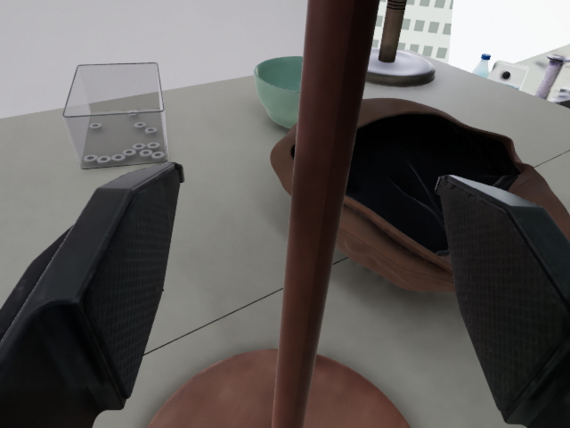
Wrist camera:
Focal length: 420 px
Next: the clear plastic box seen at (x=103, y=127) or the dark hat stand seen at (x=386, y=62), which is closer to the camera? the clear plastic box
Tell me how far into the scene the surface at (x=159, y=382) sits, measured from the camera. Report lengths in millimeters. 244 millimeters
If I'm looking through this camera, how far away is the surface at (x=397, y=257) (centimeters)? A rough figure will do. 23 centimeters
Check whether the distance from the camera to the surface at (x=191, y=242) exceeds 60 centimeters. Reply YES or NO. NO
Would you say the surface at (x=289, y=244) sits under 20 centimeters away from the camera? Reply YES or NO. YES
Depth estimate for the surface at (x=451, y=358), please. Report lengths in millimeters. 269 millimeters
